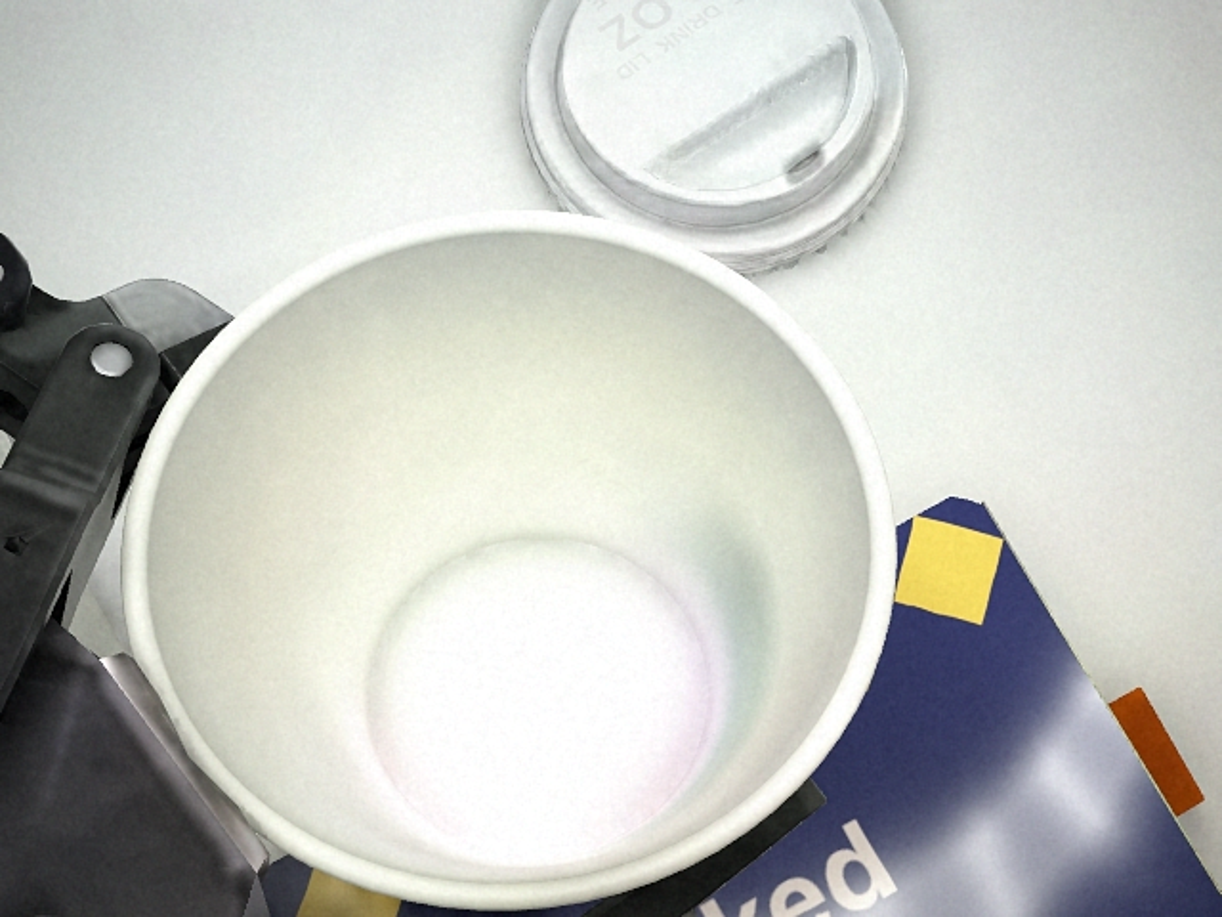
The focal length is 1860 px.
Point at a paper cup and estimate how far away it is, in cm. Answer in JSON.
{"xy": [680, 507], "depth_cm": 29.5}
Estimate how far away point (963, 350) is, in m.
0.424
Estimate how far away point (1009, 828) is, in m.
0.352
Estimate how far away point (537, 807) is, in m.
0.318
